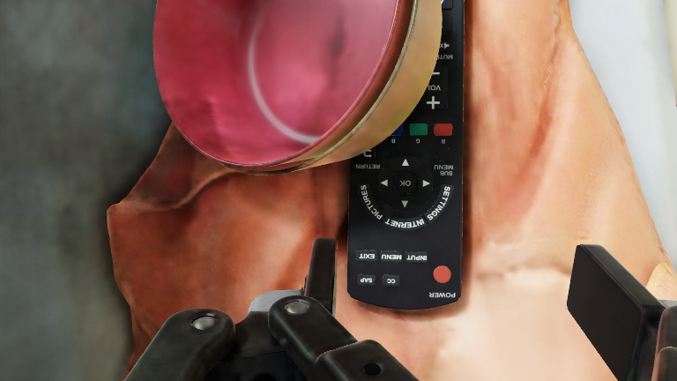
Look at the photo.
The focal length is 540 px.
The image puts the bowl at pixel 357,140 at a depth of 19.6 cm.
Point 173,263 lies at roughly 24.6 cm from the camera.
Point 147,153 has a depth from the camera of 27.2 cm.
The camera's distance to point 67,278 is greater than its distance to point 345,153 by 6.4 cm.
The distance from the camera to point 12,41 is 27.3 cm.
